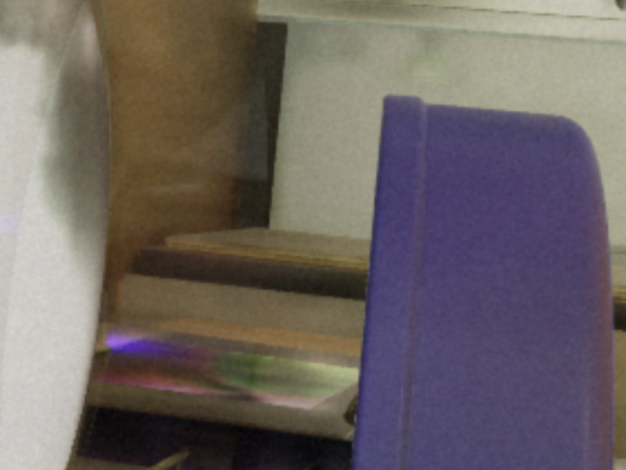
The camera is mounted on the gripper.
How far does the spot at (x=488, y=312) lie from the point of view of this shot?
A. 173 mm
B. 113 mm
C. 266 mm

A

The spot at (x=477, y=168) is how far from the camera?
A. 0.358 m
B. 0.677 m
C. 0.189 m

C

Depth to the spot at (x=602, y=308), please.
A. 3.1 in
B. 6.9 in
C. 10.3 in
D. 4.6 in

B

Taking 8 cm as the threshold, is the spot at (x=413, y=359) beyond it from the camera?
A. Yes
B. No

A

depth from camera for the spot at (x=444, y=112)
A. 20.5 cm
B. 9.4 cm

A

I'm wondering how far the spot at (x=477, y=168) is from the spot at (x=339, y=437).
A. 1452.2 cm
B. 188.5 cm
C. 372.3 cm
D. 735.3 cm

B

